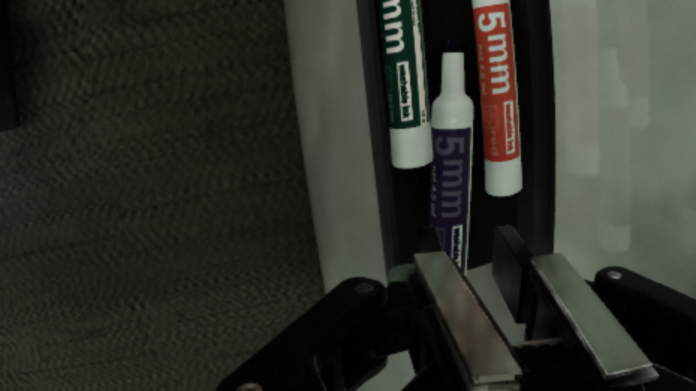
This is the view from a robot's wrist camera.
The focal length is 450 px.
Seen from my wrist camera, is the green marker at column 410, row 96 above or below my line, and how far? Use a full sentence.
To bring the jaws onto the green marker at column 410, row 96 vertically in the wrist view, the gripper should travel 5.8 centimeters up.
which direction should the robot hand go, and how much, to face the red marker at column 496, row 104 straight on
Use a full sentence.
Lining the jaws up with the red marker at column 496, row 104 requires a translation of 1.5 centimeters right and 5.5 centimeters up.
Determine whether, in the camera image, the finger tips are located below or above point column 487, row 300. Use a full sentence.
In the camera image, the finger tips are above point column 487, row 300.
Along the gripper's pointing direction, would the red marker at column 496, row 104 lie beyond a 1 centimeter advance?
Yes.
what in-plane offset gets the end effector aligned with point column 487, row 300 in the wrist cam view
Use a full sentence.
Aiming the tool tip at point column 487, row 300 without moving forward requires 3.7 centimeters right and 8.0 centimeters down.
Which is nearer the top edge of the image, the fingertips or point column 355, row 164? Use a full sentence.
Point column 355, row 164 is closer to the top edge than the fingertips.
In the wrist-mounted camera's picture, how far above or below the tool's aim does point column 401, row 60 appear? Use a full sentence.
Viewed through the wrist-mounted camera, point column 401, row 60 is displaced vertically from the gripper's boresight by 7.2 centimeters up.
